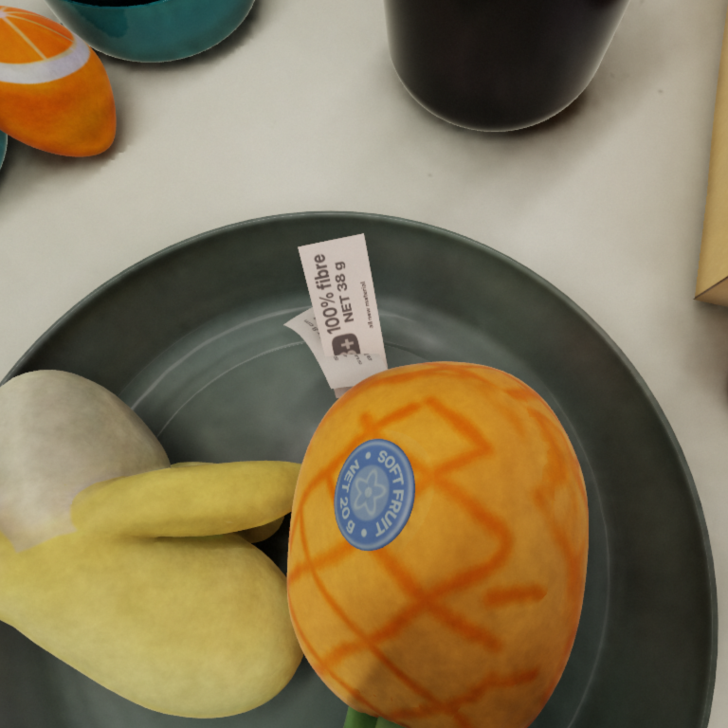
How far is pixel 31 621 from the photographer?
103mm

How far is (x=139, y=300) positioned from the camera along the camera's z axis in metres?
0.169

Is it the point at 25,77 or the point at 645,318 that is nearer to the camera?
the point at 645,318

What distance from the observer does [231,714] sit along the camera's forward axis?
10.7 cm

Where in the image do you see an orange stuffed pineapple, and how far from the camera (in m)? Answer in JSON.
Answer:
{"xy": [464, 462], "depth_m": 0.079}

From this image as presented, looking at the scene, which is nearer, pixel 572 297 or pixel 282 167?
pixel 572 297

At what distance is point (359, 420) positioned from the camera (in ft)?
0.318

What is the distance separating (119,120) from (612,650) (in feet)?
1.072

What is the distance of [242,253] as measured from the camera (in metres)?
0.171

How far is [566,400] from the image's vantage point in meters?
0.153

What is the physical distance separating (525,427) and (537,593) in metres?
0.034

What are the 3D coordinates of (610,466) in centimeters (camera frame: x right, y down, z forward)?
(9.5, 4.0, 13.9)

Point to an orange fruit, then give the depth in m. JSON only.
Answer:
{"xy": [45, 68], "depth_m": 0.199}

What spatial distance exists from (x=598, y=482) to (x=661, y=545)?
0.029m

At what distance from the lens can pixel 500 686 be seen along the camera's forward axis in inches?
2.68

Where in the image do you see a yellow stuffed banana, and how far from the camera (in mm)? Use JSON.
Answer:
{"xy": [43, 557], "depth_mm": 103}

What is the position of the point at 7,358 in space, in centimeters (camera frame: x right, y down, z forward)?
(-15.6, 0.0, 20.0)

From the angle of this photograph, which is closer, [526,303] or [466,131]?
[526,303]

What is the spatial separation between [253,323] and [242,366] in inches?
0.77

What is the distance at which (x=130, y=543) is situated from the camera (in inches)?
4.37
